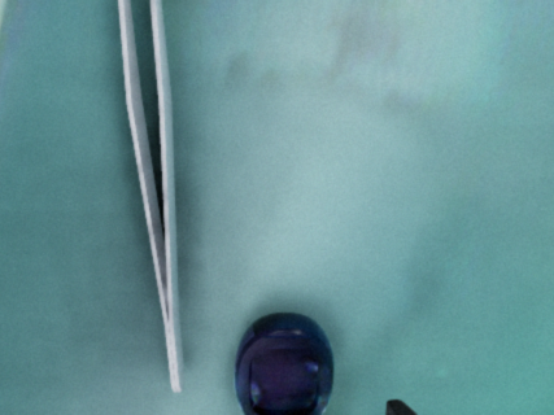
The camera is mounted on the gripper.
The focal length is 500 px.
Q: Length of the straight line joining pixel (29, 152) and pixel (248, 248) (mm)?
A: approximately 51 millimetres
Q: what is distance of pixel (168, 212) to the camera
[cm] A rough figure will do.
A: approximately 10 centimetres
